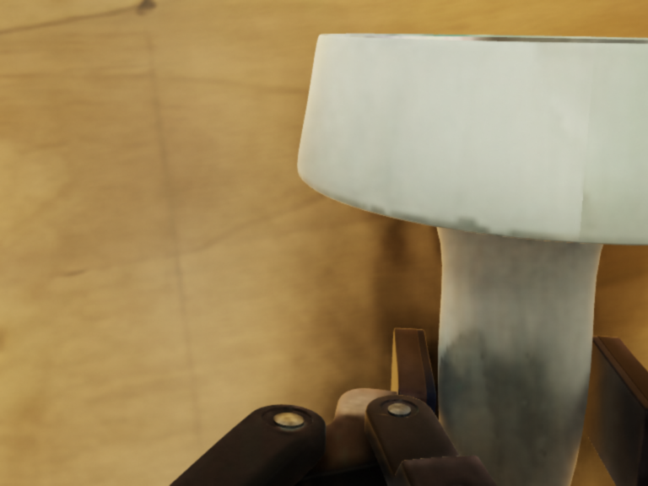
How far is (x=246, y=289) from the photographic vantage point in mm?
187

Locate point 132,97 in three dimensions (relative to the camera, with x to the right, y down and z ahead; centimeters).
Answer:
(-5.4, -4.1, 20.0)

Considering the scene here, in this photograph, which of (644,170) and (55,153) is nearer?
(644,170)

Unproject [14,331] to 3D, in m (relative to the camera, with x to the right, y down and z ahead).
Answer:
(-0.081, 0.023, 0.188)

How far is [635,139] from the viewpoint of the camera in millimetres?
89

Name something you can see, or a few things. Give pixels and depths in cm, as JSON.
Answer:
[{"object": "controller", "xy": [486, 149], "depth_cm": 9.4}]

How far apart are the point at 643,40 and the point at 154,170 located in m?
0.12

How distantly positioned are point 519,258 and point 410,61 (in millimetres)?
53

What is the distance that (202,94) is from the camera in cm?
19.9

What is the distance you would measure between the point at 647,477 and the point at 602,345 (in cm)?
3.2

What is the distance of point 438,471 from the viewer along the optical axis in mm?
97

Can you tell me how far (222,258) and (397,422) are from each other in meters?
0.09

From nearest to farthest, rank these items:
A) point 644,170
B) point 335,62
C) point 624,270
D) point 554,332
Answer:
point 644,170 → point 335,62 → point 554,332 → point 624,270

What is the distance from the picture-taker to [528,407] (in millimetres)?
141

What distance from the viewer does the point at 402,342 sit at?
15.5 cm

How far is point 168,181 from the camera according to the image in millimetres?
195

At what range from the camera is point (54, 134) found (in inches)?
7.84

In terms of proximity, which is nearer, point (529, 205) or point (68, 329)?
point (529, 205)
